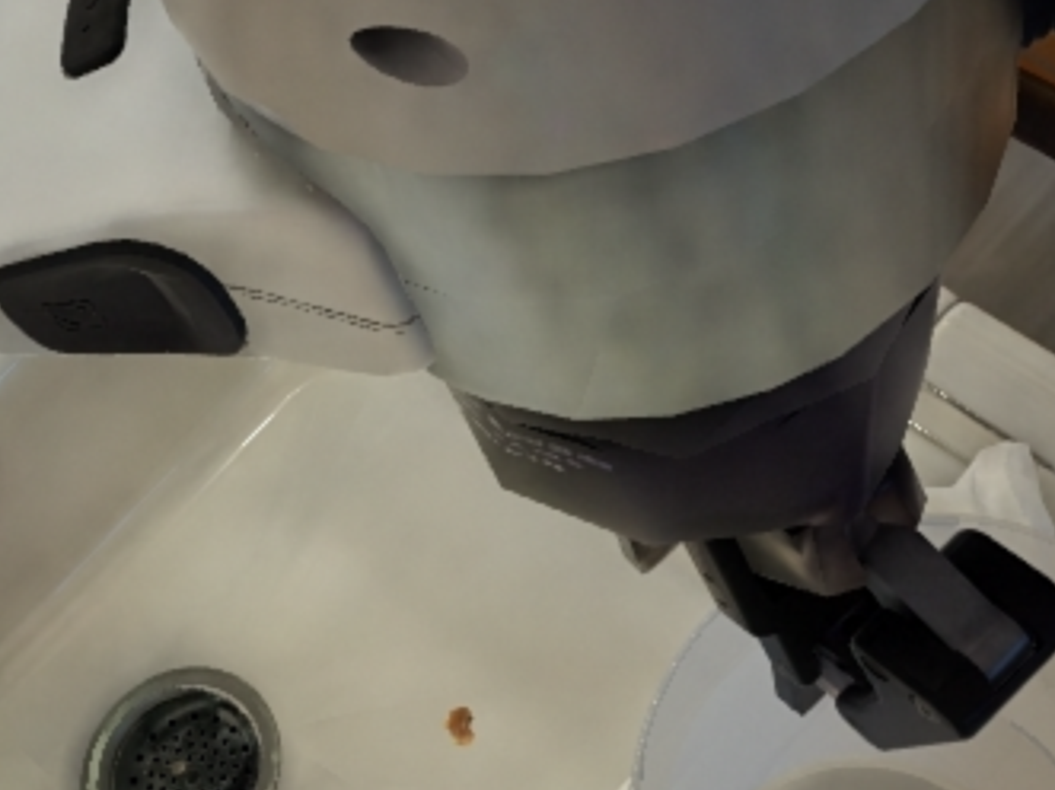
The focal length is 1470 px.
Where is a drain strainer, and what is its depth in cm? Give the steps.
Position in the image: (151, 785)
Opposite edges: (109, 774), (257, 774)
Apparent size = 257 - 109 = 148 px
Actual size ~ 8.2 cm
Distance from the camera = focal length * actual size / apparent size = 1470 * 8.2 / 148 = 81.4 cm
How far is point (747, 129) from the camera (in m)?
0.127
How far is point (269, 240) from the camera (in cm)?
15.0
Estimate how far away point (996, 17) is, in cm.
14.0
